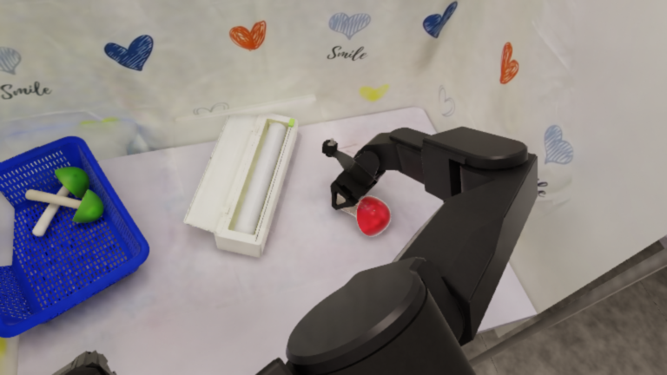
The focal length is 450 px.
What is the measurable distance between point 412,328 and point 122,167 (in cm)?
91.8

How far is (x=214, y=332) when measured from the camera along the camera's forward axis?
858 mm

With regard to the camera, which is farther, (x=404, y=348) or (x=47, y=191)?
(x=47, y=191)

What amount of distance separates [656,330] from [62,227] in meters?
2.106

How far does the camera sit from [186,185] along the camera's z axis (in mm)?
1027

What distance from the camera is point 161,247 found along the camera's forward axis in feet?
3.076

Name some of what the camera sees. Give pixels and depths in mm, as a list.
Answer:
- blue basket [78, 148]: 931 mm
- red mushroom [371, 207]: 969 mm
- green mushroom [92, 210]: 901 mm
- white roll [241, 220]: 926 mm

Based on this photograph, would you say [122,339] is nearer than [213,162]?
Yes

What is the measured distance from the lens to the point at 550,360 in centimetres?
166.8

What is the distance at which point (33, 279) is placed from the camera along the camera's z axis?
2.853ft

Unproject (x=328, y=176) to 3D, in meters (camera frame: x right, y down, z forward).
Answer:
(-0.012, -0.027, 1.091)

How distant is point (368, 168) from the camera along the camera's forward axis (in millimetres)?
884

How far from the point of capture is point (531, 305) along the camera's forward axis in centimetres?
97.3

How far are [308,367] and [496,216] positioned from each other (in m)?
0.267

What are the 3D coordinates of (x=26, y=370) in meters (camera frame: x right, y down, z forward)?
(-0.540, 0.321, 0.784)

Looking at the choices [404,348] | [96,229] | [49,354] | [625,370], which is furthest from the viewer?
[625,370]

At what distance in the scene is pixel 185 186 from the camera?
102.5 centimetres

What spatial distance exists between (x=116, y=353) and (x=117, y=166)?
42.6 centimetres
